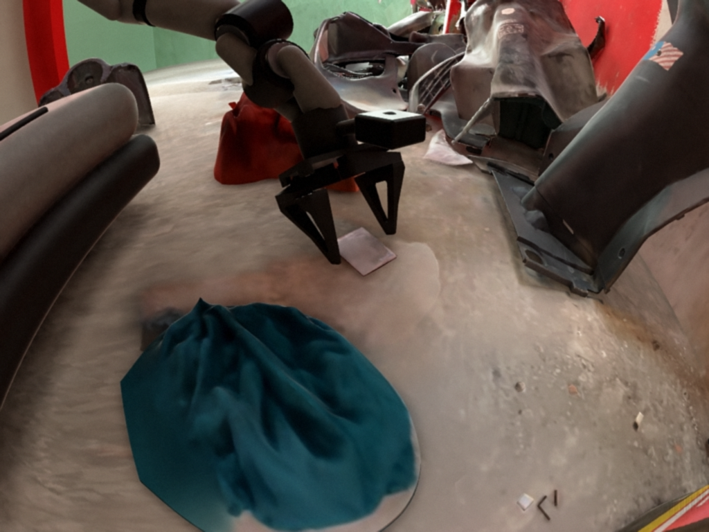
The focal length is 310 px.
Need to know how much deeper point column 231, row 1 is than the teal cloth at column 310, row 429. I need it in m. 0.04 m
How far does the camera sit from the dark grey curved panel at column 643, row 179, in m? 0.24 m
How much farther from the camera is point column 660, row 225 than point column 4, row 270, in m? 0.07 m
how far away is point column 164, row 357 from the camera in this shot
I need it in m. 0.19 m
The dark grey curved panel at column 643, row 179 and the teal cloth at column 310, row 429: distance, in m? 0.43 m
Find out if point column 56, row 290 is farther than 0.08 m from the camera Yes
